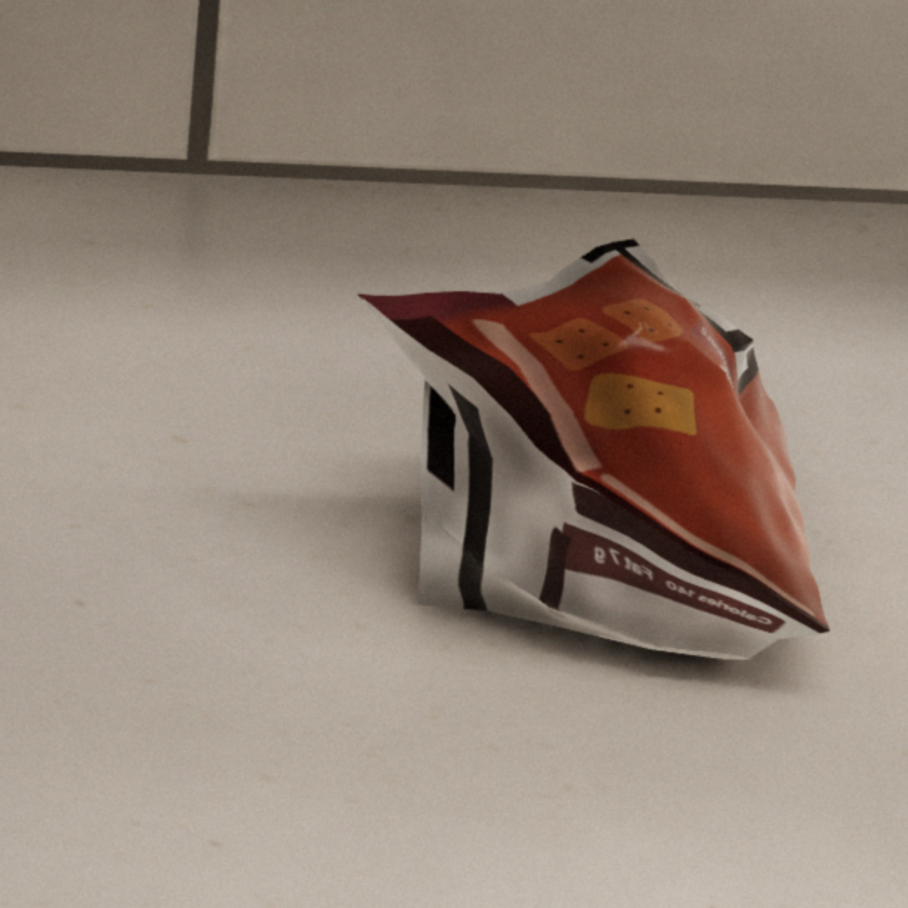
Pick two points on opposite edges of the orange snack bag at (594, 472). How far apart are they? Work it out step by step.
Real size ≈ 9.1 cm
Opposite edges: (553, 276), (630, 644)
Size in the image = √((630 - 553)² + (644 - 276)²) = 376 px
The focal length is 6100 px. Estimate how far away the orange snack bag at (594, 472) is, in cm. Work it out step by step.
Distance from the camera = focal length × real size / size in the image = 6100 × 9.1 / 376 = 147.6 cm
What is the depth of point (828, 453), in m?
1.560
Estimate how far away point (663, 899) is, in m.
1.354
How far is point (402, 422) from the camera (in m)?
1.546
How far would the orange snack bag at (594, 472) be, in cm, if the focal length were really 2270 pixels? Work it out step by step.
Distance from the camera = focal length × real size / size in the image = 2270 × 9.1 / 376 = 54.9 cm
